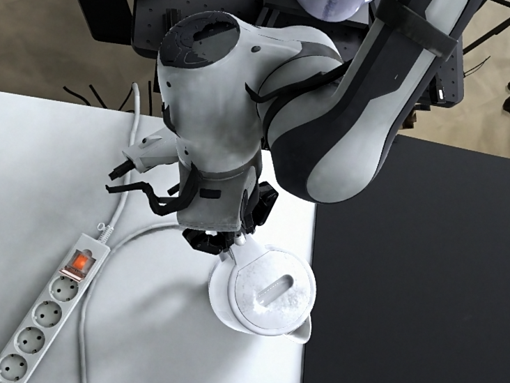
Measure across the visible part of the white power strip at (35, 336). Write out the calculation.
Physical size ~ 5.0 cm
Edge pixels: (19, 325), (49, 346)
Apparent size = sqrt((49 - 19)**2 + (346 - 325)**2) = 37 px
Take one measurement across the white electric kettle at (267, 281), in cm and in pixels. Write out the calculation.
Physical size ~ 12.2 cm
Edge pixels: (253, 334), (277, 244)
Apparent size = sqrt((277 - 253)**2 + (334 - 244)**2) = 93 px
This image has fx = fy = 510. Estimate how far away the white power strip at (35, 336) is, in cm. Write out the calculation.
Depth = focal length * physical size / apparent size = 510 * 5.0 / 37 = 68.9 cm
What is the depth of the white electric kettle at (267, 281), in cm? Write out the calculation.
Depth = focal length * physical size / apparent size = 510 * 12.2 / 93 = 66.9 cm
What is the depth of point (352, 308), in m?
0.93
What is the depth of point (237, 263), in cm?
67.1
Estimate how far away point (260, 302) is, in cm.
67.9
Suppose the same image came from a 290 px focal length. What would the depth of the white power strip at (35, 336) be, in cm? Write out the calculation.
Depth = focal length * physical size / apparent size = 290 * 5.0 / 37 = 39.2 cm
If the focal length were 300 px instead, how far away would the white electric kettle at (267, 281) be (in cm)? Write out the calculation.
Depth = focal length * physical size / apparent size = 300 * 12.2 / 93 = 39.4 cm
